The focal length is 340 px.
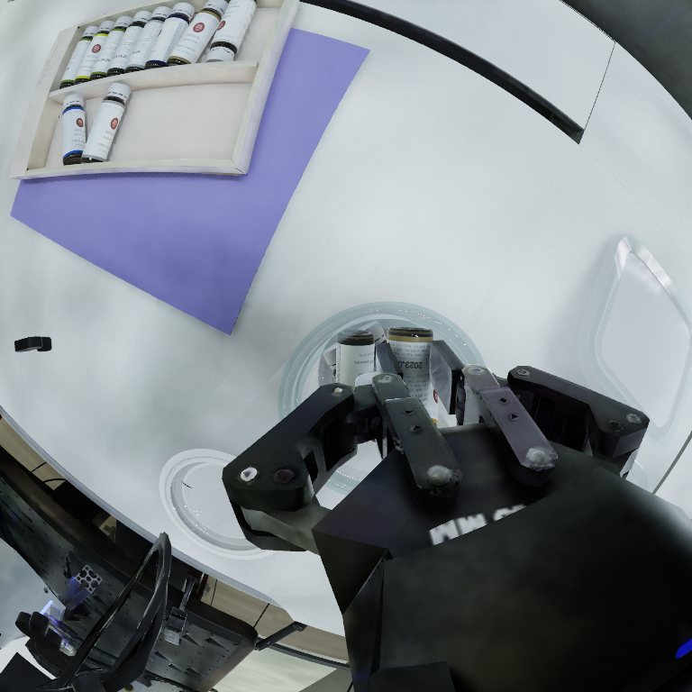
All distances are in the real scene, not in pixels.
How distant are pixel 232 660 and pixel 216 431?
398 millimetres

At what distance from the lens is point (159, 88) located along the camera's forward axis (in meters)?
0.213

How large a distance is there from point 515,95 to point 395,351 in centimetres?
36.9

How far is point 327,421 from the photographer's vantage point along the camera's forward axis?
0.108 metres

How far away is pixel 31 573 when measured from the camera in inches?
10.59

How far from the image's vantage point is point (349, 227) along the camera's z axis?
23.9cm

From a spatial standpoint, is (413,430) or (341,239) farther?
(341,239)

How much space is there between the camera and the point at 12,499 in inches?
11.66

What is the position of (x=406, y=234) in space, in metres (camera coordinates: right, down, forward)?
(0.044, -0.080, 0.238)

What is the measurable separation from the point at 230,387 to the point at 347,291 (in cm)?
12.2

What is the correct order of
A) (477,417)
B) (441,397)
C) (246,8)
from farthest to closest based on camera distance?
(246,8) → (441,397) → (477,417)

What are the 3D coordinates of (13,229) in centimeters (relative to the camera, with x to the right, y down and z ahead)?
(-37.8, -13.3, 24.6)

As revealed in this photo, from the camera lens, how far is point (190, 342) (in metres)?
0.262

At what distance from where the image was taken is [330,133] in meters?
0.224

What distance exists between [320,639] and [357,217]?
1.944 m

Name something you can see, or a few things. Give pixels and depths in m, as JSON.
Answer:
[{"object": "white bottle", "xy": [192, 34], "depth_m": 0.181}, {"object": "purple sheet", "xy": [194, 262], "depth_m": 0.247}]

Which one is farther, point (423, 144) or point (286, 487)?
point (423, 144)

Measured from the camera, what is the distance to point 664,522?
2.9cm
